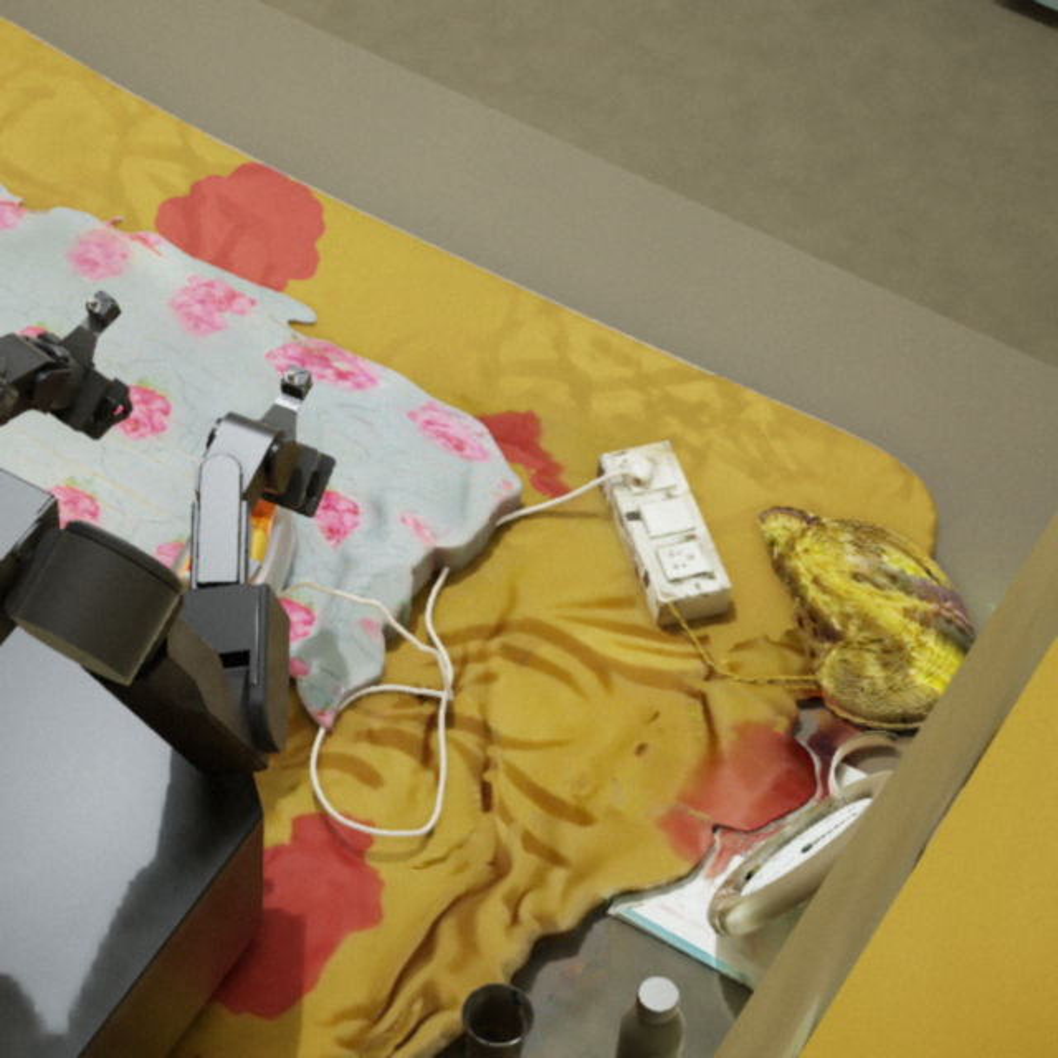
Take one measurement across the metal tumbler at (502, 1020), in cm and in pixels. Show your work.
Physical size ≈ 7.1 cm
Opposite edges: (462, 1020), (533, 1020)
Apparent size = 533 − 462 = 71 px
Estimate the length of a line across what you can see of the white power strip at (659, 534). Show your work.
Physical size ≈ 9.4 cm
Opposite edges: (625, 549), (702, 517)
Apparent size = √((702 − 625)² + (549 − 517)²) = 83 px
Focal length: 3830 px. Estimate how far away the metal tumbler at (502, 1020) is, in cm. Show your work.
Depth = focal length × physical size ÷ apparent size = 3830 × 7.1 ÷ 71 = 383.0 cm
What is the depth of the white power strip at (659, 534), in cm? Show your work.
Depth = focal length × physical size ÷ apparent size = 3830 × 9.4 ÷ 83 = 433.8 cm
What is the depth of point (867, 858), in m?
3.761
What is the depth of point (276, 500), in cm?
397.5
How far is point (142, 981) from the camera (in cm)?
367.9
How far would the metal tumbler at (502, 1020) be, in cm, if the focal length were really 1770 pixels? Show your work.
Depth = focal length × physical size ÷ apparent size = 1770 × 7.1 ÷ 71 = 177.0 cm
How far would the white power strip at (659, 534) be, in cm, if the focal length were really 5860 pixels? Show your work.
Depth = focal length × physical size ÷ apparent size = 5860 × 9.4 ÷ 83 = 663.7 cm
